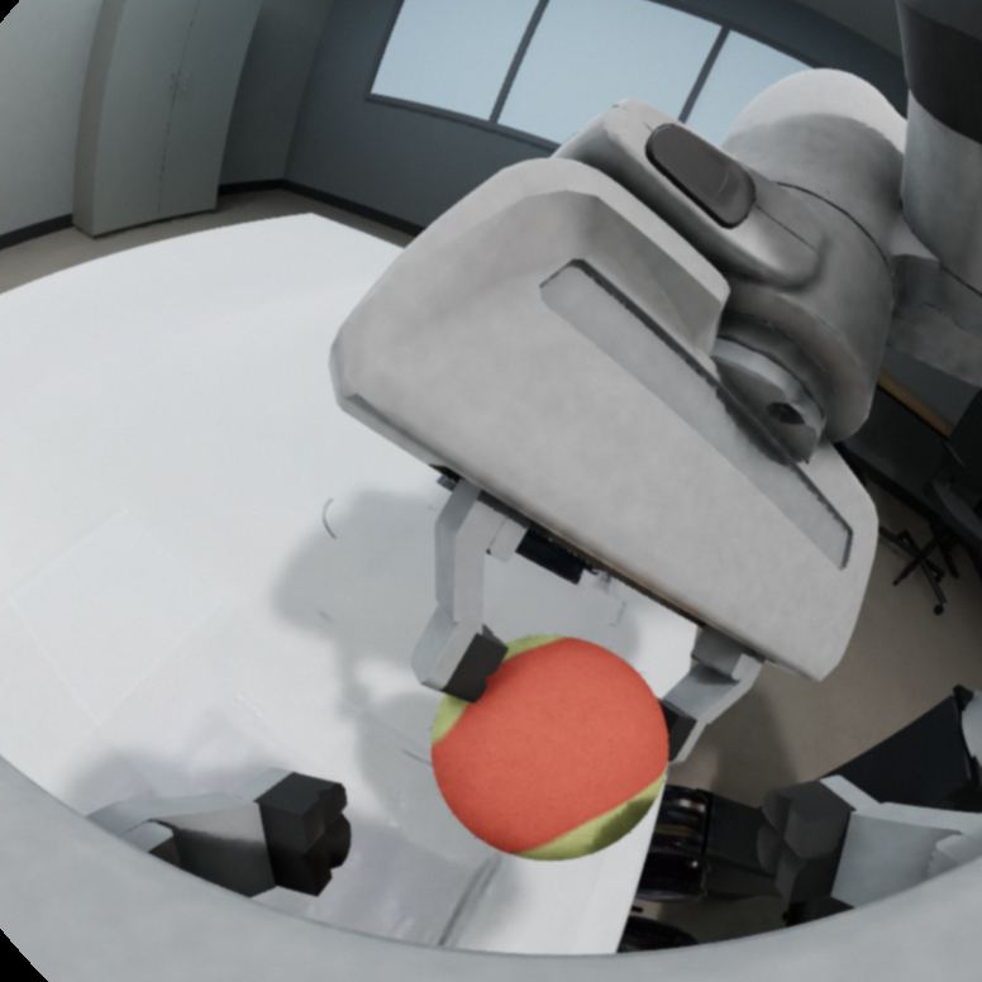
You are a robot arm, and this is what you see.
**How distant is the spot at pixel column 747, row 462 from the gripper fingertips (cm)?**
10.5 centimeters.

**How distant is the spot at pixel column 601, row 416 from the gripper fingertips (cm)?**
8.5 centimeters.

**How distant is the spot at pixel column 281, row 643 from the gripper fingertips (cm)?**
20.7 centimeters.

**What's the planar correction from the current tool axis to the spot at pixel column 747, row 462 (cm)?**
Right by 5.4 centimeters, up by 7.7 centimeters.

